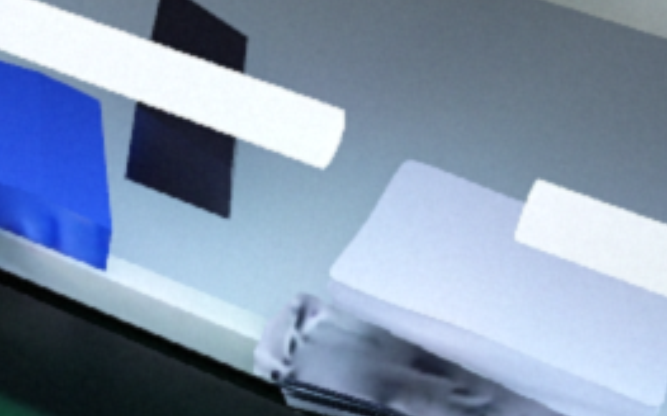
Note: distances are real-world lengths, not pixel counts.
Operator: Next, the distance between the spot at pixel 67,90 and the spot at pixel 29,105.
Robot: Around 4.6 cm
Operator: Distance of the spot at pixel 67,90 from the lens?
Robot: Around 123.7 cm
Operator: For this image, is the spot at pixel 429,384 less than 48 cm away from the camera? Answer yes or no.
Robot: No
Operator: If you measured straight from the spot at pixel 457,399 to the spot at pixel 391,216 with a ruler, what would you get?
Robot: Around 19.7 cm
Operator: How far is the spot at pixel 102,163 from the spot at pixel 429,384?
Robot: Around 36.8 cm
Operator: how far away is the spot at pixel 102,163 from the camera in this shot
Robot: Around 116.5 cm
